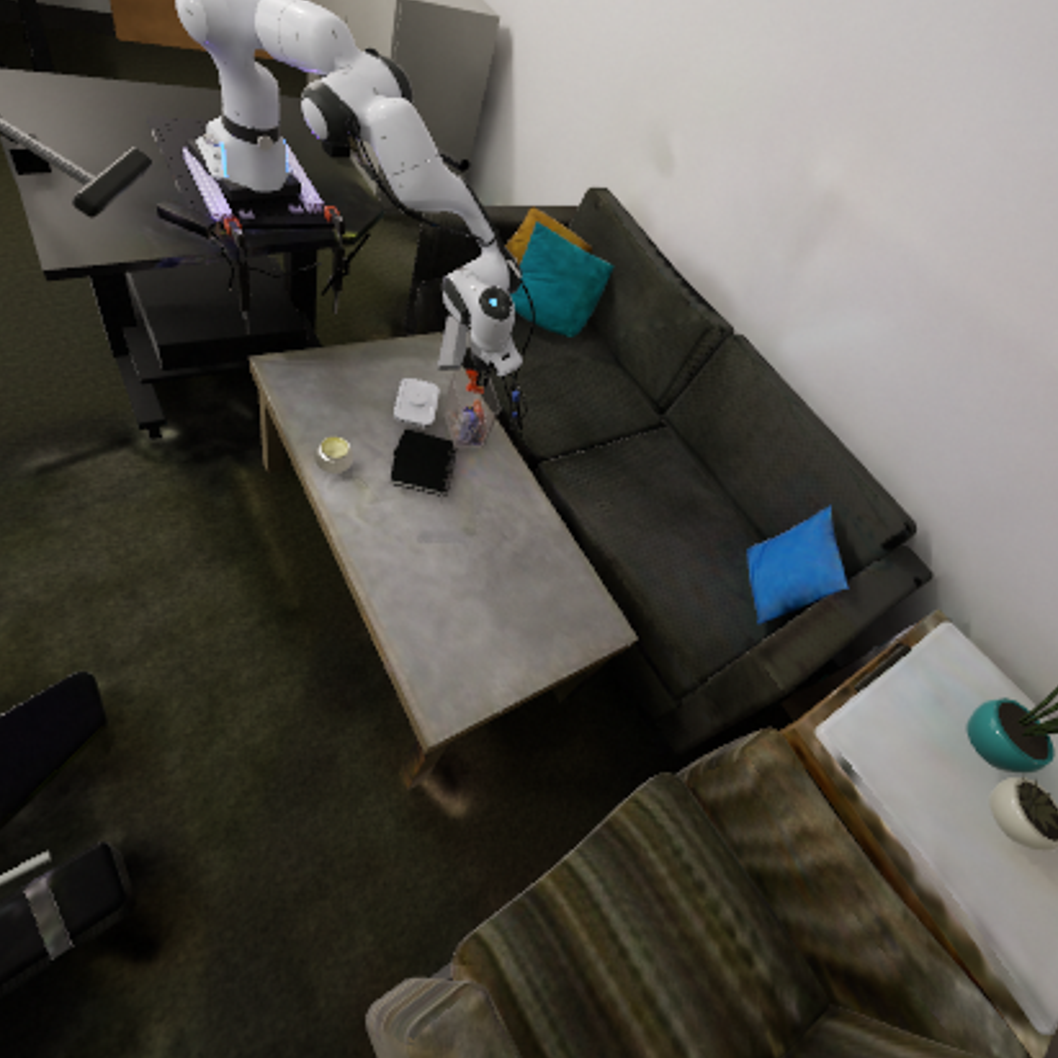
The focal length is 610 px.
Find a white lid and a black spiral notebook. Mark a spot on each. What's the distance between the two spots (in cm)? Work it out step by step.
White lid: pixel (410, 413), depth ≈ 163.8 cm
Black spiral notebook: pixel (428, 454), depth ≈ 159.1 cm
Offset across the image ≈ 12.7 cm
Depth offset = 163.8 - 159.1 = 4.7 cm
Straight-line distance = sqrt(offset across the image^2 + depth offset^2) = sqrt(12.7^2 + 4.7^2) = 13.5 cm
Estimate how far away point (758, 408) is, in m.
1.851
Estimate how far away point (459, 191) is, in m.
1.212
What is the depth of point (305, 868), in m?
1.371
